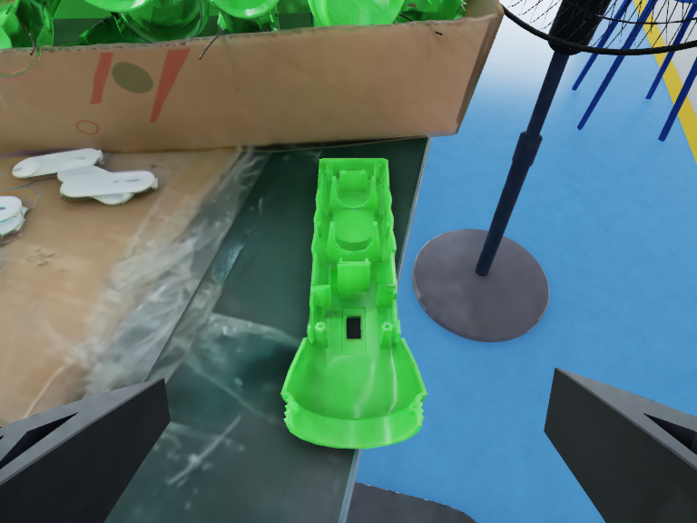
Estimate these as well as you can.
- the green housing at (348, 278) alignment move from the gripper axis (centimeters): left by 0.2, down by 1.6
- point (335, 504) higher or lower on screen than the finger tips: lower
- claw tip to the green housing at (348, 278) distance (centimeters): 11.5
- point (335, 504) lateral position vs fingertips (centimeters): left by 0.7
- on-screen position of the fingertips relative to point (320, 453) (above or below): above
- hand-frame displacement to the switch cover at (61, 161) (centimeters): left by 17.1, up by 3.2, forward by 18.3
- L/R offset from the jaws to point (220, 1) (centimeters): left by 7.7
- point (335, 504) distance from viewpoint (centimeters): 16.3
